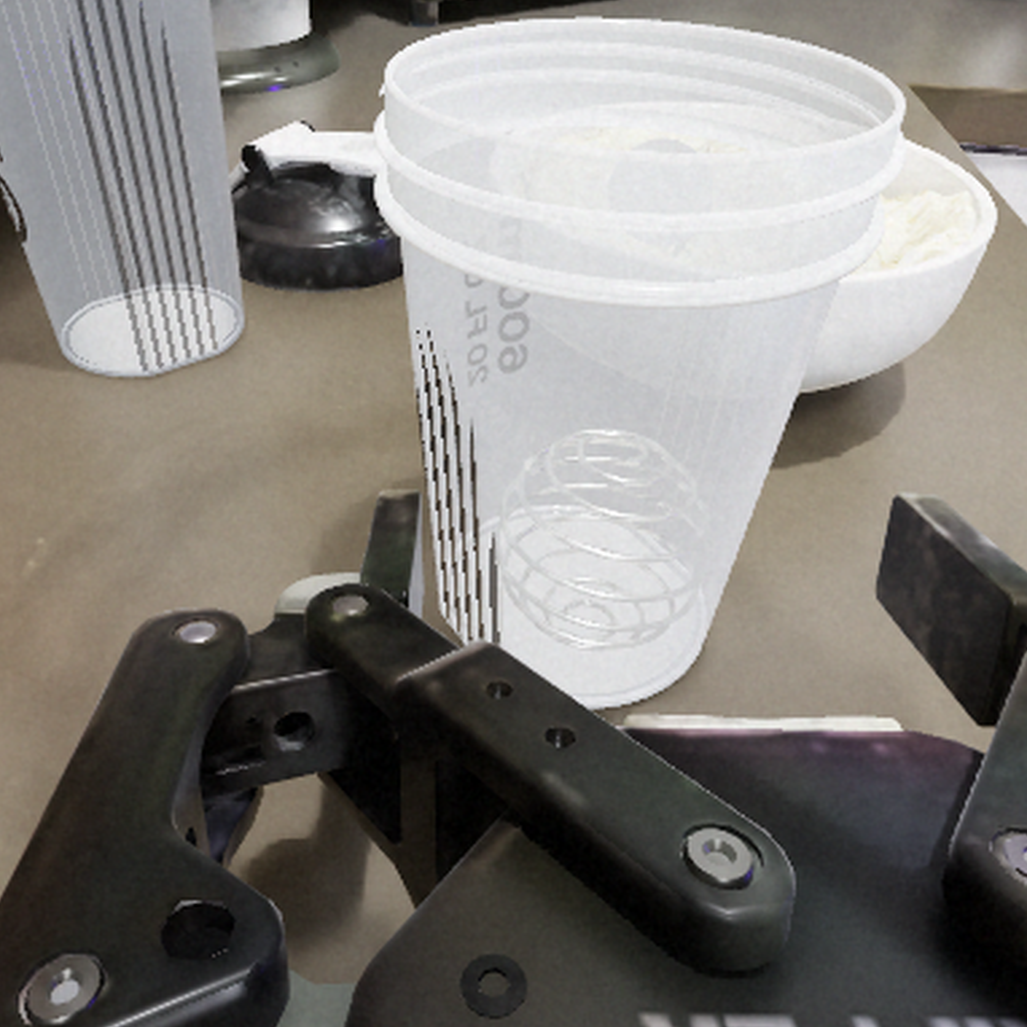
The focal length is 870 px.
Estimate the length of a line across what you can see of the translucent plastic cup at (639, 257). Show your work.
Real size ≈ 15.0 cm
Edges: (639, 18), (639, 699)
Apparent size = 699 - 18 = 681 px
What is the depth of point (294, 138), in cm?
38.9
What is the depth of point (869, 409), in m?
0.30
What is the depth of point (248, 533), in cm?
25.3
